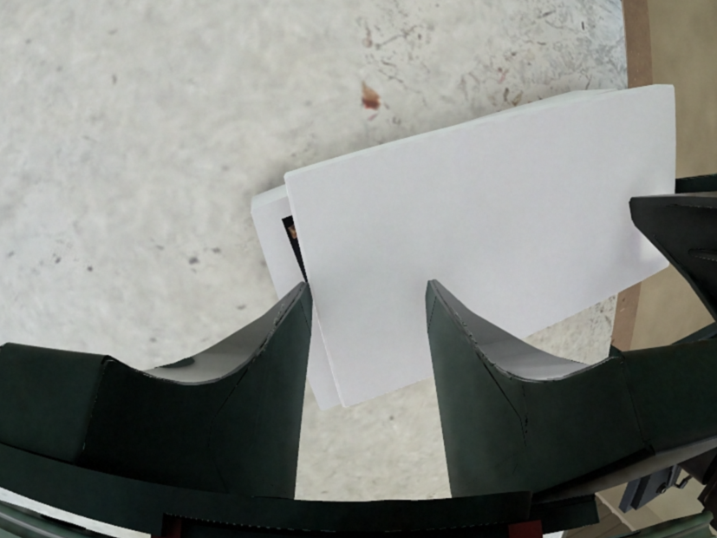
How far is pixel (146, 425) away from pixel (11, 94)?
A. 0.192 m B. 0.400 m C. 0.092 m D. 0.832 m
A
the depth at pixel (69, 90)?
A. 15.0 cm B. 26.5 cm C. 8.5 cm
A
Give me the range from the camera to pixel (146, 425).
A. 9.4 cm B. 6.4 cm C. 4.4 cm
C
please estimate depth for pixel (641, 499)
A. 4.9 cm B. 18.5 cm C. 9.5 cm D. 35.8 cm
D
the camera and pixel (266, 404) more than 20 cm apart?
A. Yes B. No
B
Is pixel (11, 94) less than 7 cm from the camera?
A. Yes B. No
B
